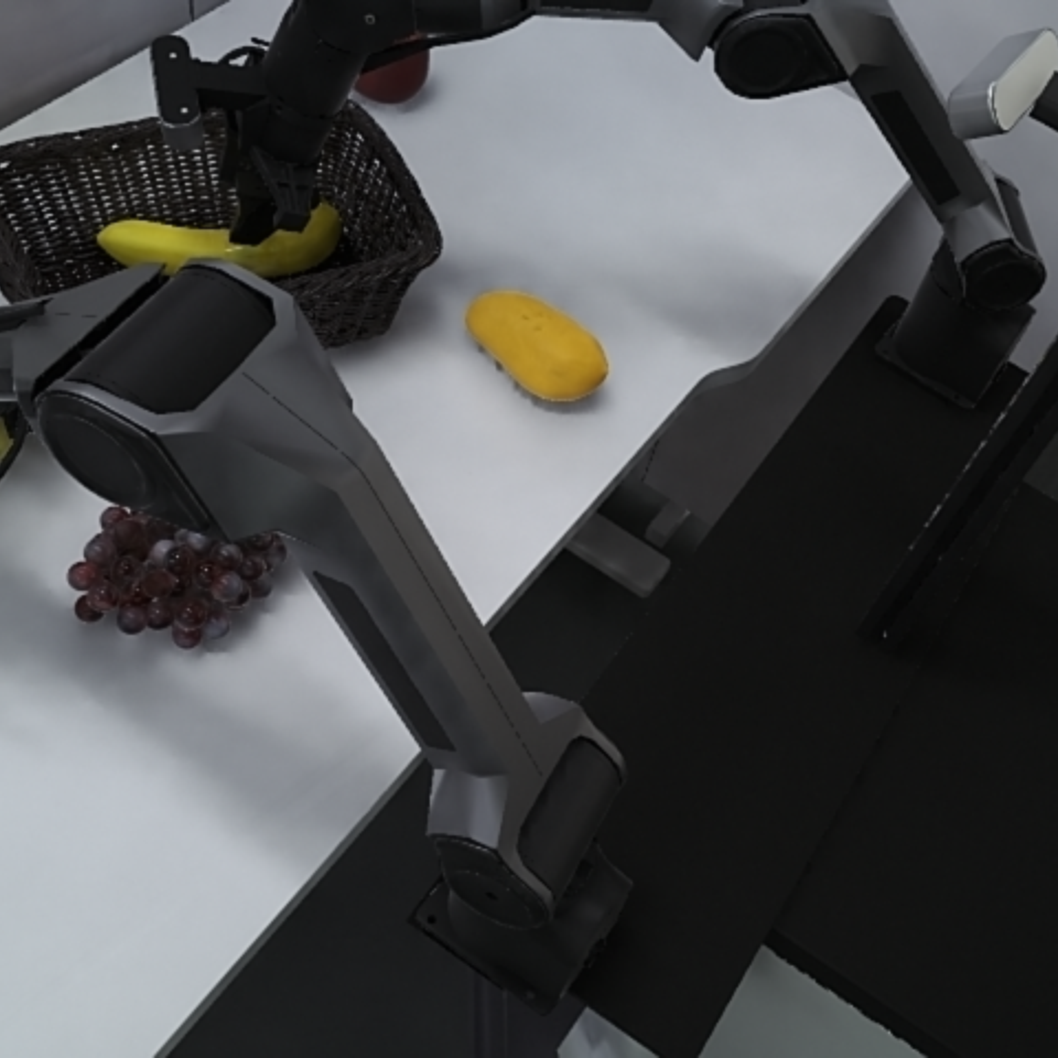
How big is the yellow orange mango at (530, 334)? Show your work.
Real size ≈ 11.1 cm
Opposite edges: (489, 293), (590, 394)
Size in the image = √((590 − 489)² + (394 − 293)²) = 143 px
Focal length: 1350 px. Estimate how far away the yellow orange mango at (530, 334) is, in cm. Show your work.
Depth = focal length × real size / size in the image = 1350 × 11.1 / 143 = 104.8 cm
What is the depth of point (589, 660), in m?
1.789
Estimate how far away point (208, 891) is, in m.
0.781
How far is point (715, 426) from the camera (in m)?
1.785
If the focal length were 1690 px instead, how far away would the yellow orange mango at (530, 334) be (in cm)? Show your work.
Depth = focal length × real size / size in the image = 1690 × 11.1 / 143 = 131.2 cm
